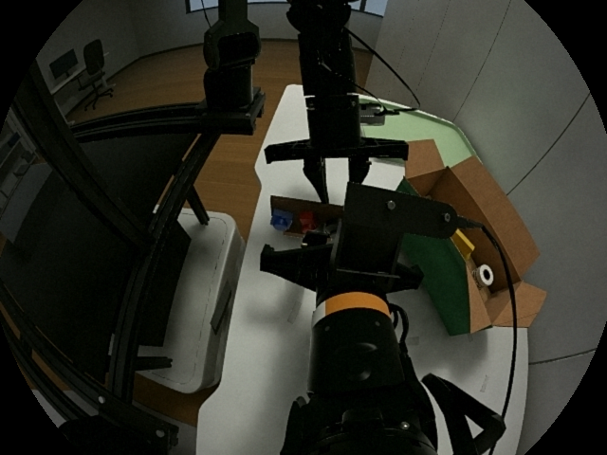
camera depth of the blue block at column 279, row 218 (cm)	27.9
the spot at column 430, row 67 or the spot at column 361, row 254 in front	spot at column 361, row 254
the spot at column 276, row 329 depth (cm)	25.3
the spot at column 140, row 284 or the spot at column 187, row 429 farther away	spot at column 187, row 429
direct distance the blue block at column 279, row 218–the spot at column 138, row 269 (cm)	23.2
